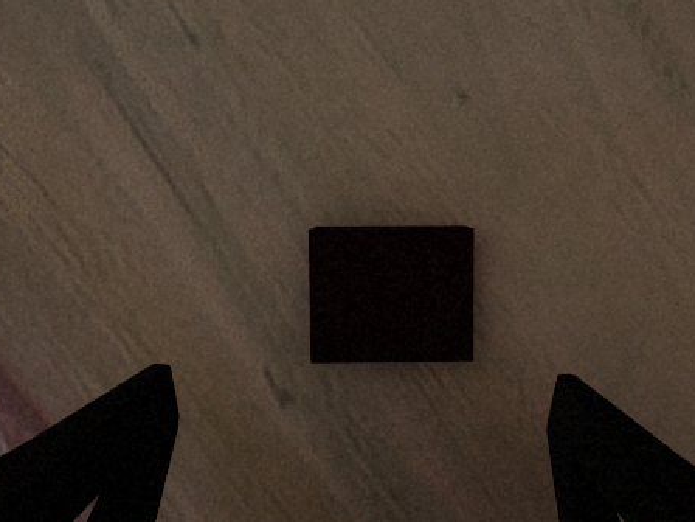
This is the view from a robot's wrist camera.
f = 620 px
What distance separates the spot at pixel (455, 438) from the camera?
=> 18.0 centimeters
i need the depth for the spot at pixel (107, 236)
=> 18.2 centimeters
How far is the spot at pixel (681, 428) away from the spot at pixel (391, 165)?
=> 11.4 centimeters
